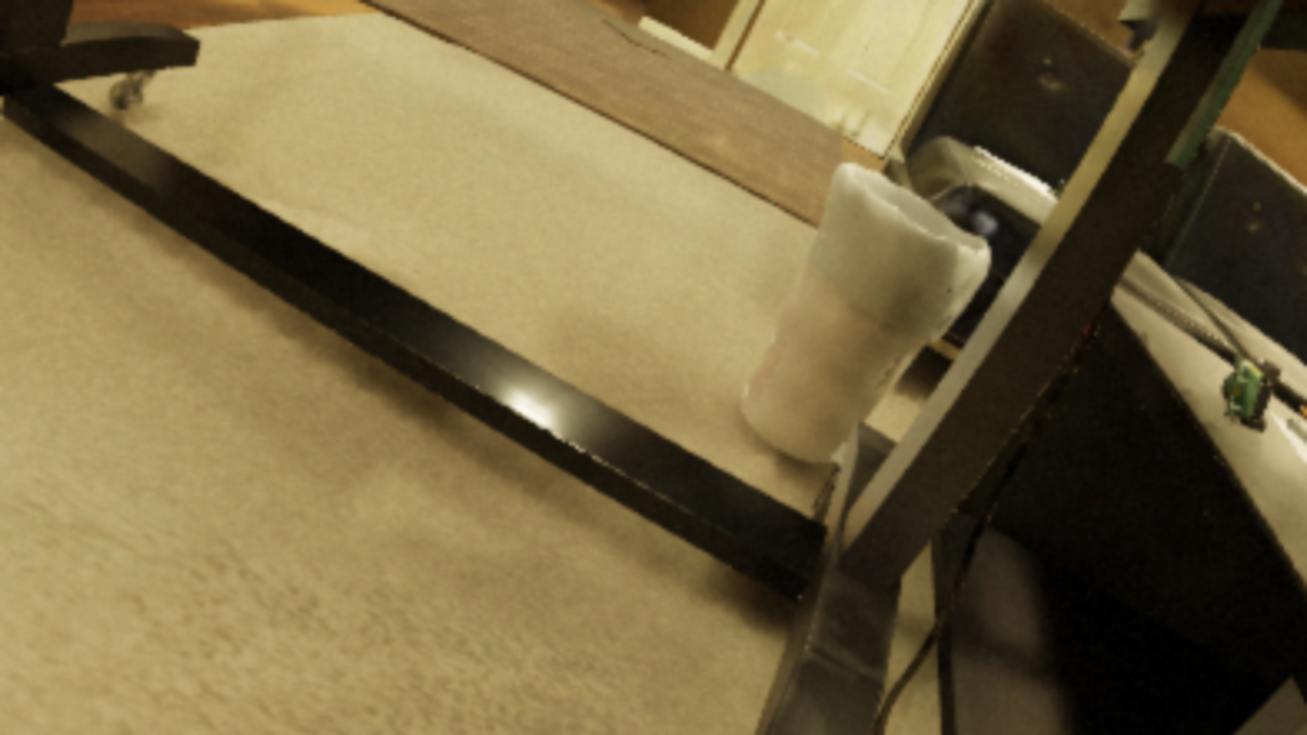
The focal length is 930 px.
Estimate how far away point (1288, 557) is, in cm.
46.6
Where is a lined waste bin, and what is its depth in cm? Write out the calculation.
Location: (793, 400)
Edges: (794, 455), (922, 199)
Apparent span = sqrt((922 - 794)^2 + (455 - 199)^2) = 286 px
Physical span ≈ 37.2 cm
Depth = focal length * physical span / apparent span = 930 * 37.2 / 286 = 121.0 cm
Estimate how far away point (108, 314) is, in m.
0.809
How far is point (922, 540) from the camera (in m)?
0.707
